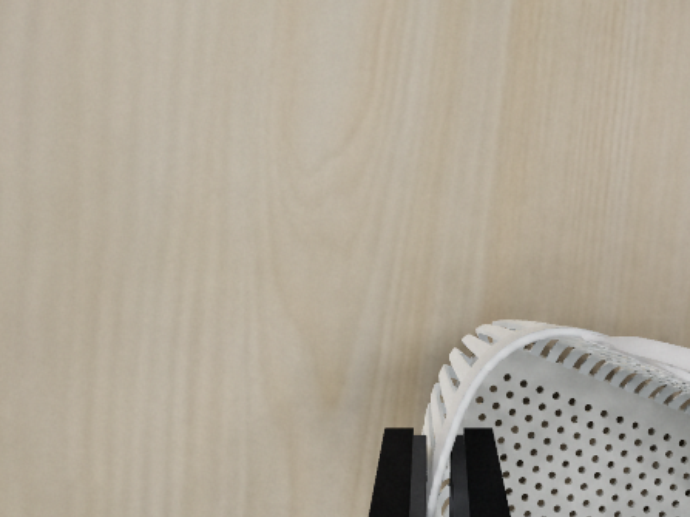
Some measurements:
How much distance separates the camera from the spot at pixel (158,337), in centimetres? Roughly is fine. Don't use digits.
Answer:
twenty-three centimetres
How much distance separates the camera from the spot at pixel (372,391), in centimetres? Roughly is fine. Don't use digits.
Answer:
twenty-two centimetres
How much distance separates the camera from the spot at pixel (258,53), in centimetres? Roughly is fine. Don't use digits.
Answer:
twenty-three centimetres
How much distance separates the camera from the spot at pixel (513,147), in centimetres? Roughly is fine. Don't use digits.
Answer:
twenty-two centimetres
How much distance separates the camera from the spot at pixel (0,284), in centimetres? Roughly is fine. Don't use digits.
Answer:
twenty-three centimetres
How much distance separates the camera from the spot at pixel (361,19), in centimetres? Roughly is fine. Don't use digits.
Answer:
twenty-two centimetres
